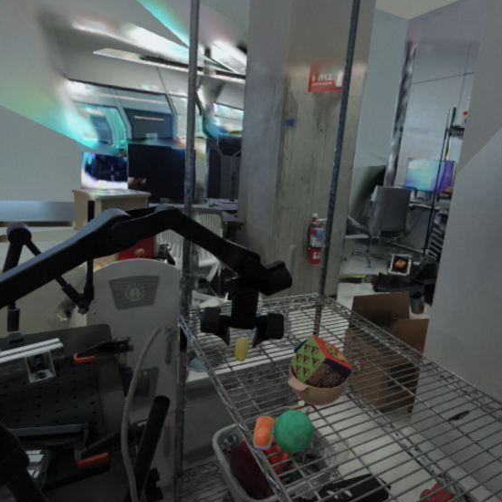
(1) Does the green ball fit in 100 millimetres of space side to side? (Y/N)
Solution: Y
